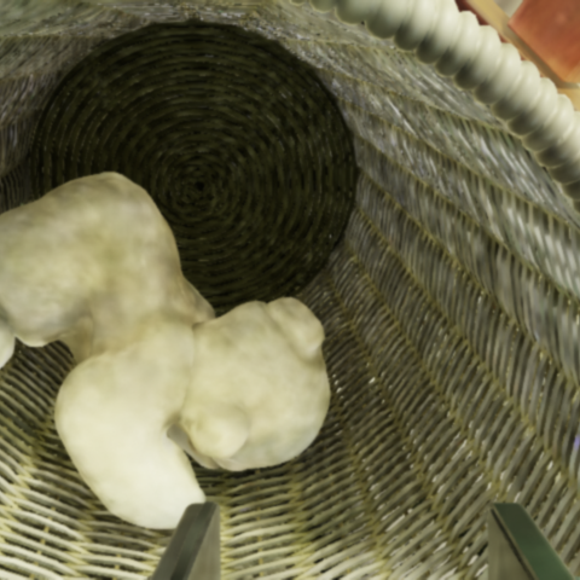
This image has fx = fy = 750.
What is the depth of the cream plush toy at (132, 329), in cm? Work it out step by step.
True span ≈ 15.0 cm
Edge pixels: (16, 207), (264, 467)
Span in the image = √((264 − 16)² + (467 − 207)²) = 359 px
Depth = focal length × true span / span in the image = 750 × 15.0 / 359 = 31.3 cm
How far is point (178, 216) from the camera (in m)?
0.435
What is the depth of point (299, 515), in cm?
34.3
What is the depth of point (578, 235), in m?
0.187
